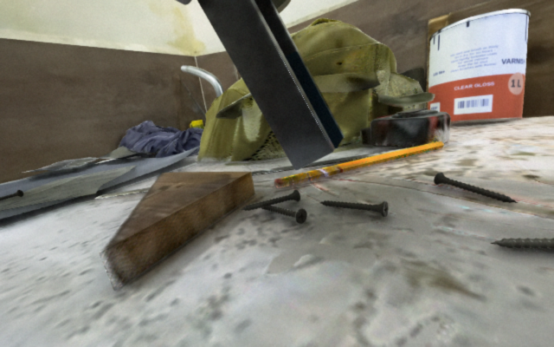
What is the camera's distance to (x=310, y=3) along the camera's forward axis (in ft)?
1.838

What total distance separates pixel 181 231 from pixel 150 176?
0.211 m

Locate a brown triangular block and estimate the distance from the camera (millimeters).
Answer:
(164, 210), 119 millimeters

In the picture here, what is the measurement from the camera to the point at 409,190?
14.3 centimetres

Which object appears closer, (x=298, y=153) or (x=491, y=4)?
(x=298, y=153)

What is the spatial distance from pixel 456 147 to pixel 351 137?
0.106 m

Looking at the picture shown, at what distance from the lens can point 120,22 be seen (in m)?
0.574

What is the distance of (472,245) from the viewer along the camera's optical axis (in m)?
0.087

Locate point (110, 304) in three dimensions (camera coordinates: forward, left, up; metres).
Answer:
(0.085, 0.060, -0.048)

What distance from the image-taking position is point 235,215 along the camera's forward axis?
0.144 metres

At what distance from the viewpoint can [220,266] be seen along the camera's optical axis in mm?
97

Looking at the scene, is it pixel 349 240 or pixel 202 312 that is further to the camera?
pixel 349 240

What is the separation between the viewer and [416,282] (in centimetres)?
7.5

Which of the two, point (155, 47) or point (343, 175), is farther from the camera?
point (155, 47)

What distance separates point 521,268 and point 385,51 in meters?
0.257

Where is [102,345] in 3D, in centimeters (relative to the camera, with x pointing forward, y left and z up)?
(6.9, 5.1, -5.1)

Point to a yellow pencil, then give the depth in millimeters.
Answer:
[290,180], 179 millimeters

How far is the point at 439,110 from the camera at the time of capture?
34.0cm

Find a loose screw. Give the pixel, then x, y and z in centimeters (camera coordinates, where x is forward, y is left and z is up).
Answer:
(377,207), at (11.5, -5.0, -1.7)

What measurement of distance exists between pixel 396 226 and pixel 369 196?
3.7cm
